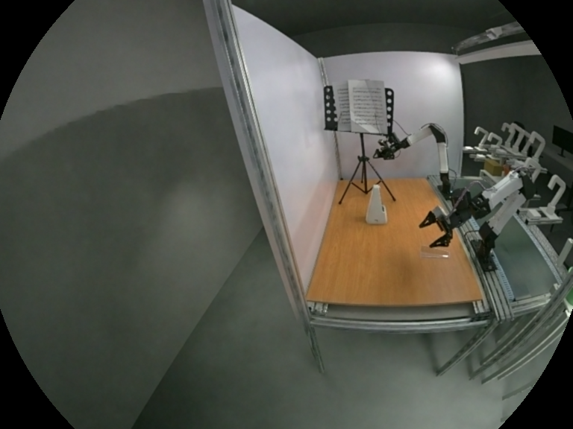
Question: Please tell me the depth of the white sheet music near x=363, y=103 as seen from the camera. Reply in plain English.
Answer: The distance between the lens and the white sheet music near x=363, y=103 is 94.9 cm.

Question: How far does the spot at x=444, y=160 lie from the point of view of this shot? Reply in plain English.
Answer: The camera is separated from the spot at x=444, y=160 by 98.6 cm.

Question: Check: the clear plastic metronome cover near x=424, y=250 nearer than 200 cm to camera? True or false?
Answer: True.

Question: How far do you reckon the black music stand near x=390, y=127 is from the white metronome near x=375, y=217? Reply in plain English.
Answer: distance from the black music stand near x=390, y=127 to the white metronome near x=375, y=217 is roughly 49.8 cm

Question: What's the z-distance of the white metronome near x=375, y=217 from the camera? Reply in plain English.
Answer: The camera sees the white metronome near x=375, y=217 at a depth of 100.0 cm.

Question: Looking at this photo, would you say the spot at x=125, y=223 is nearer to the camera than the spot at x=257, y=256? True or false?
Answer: True.

